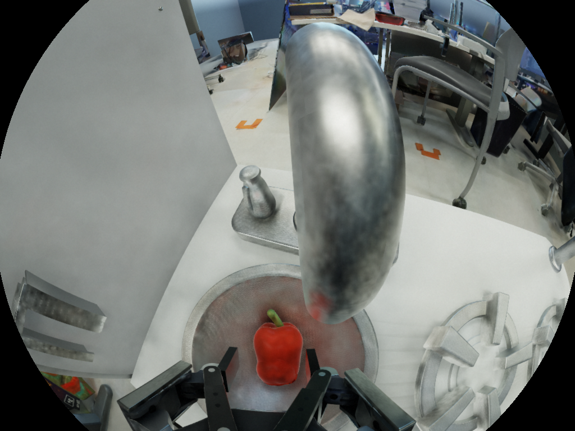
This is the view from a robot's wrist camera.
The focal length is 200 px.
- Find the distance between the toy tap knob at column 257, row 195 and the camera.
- 0.157m
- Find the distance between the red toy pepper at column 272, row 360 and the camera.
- 0.143m
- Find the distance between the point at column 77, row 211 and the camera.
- 0.079m
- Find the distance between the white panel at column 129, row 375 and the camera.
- 0.115m
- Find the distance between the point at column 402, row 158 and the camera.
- 0.025m
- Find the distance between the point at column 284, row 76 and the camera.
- 1.189m
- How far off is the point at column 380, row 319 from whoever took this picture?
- 0.134m
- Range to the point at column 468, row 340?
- 0.100m
